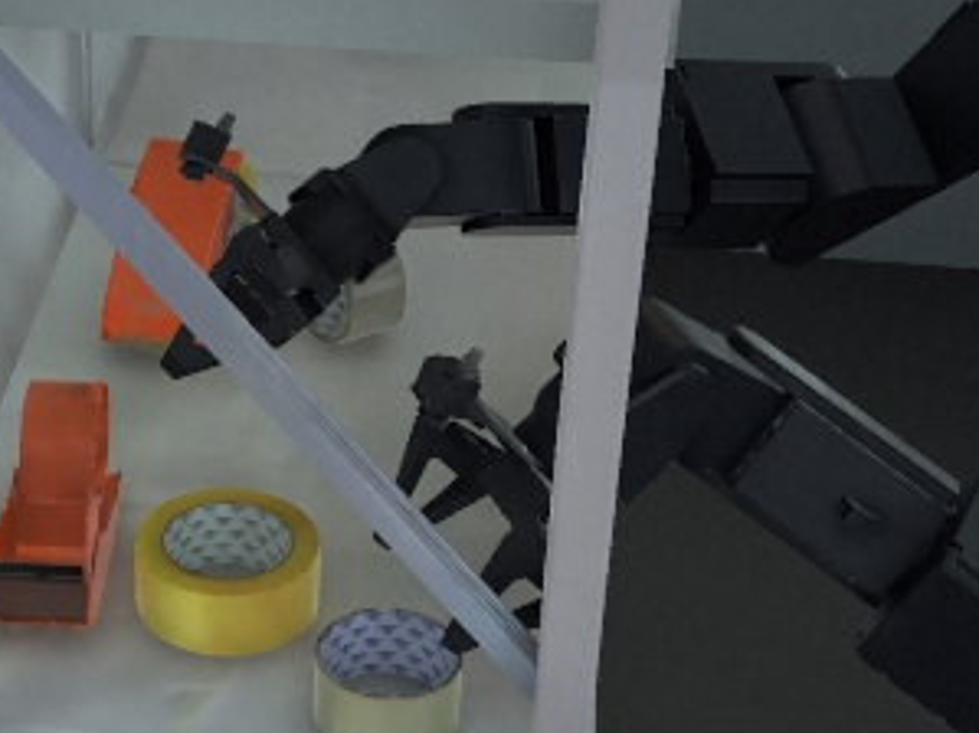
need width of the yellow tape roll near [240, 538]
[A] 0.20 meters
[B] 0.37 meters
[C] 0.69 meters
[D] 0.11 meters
[D]
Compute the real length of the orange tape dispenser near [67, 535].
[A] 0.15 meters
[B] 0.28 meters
[A]
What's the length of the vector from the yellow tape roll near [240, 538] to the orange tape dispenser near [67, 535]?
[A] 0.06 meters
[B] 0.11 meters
[B]
